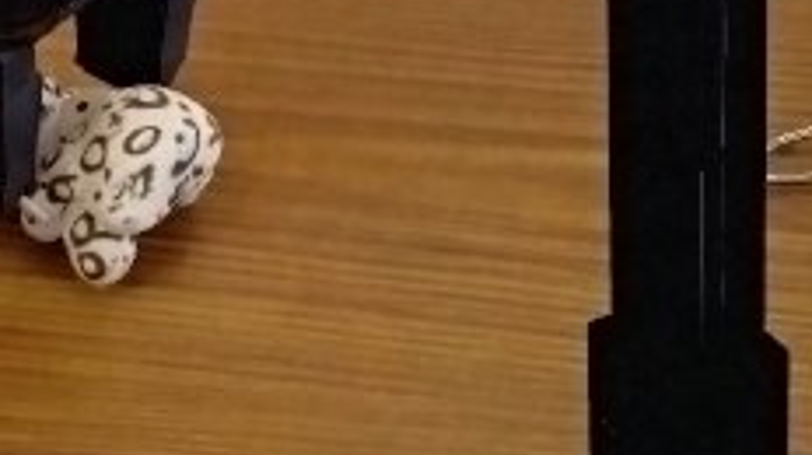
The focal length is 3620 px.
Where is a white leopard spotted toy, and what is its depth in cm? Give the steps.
Location: (138, 155)
Edge pixels: (102, 286), (134, 87)
Apparent size = √((134 − 102)² + (286 − 87)²) = 202 px
Physical size ≈ 4.9 cm
Depth = focal length × physical size / apparent size = 3620 × 4.9 / 202 = 87.8 cm
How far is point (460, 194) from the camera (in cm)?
92.1
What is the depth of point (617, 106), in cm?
60.1
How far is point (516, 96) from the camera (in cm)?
96.0
